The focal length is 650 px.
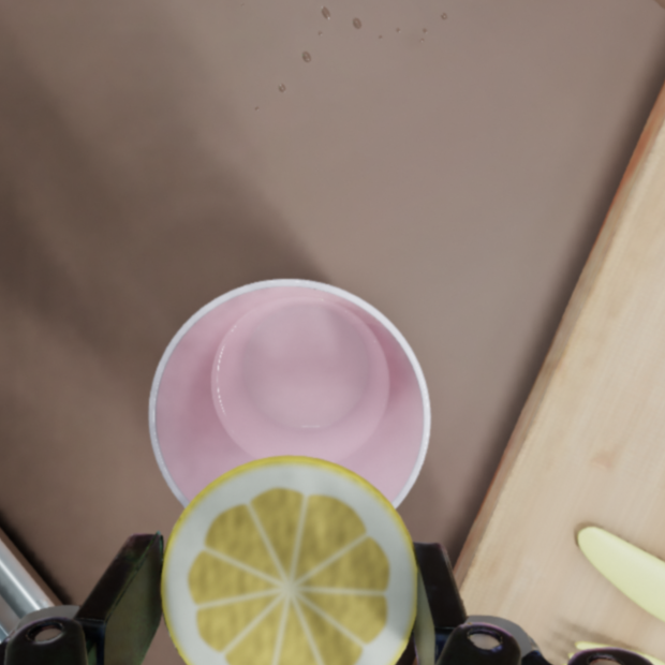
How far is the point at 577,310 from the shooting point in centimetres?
24.0

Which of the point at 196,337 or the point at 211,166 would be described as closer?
the point at 196,337

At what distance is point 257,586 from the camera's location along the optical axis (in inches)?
5.74

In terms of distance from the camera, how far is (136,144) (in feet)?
0.815

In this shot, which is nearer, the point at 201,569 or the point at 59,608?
the point at 59,608

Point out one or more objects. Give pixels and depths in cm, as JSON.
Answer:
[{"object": "yellow knife", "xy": [618, 557], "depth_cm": 24.4}]

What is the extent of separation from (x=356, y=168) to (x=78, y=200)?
0.353ft

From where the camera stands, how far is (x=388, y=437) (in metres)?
0.209

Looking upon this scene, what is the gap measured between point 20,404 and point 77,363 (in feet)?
0.097

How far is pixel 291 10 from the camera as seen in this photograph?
9.50 inches

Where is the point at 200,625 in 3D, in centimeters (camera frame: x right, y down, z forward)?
(-3.0, 6.6, 14.6)

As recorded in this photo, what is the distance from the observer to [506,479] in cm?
24.6

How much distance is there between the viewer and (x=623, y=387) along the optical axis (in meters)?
0.240

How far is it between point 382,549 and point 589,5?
21.0 cm

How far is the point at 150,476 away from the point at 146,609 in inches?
5.07

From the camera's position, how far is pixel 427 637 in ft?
0.415

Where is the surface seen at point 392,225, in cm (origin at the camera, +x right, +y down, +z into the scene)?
(2.3, -4.1, 25.1)

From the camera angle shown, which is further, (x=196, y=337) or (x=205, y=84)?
(x=205, y=84)
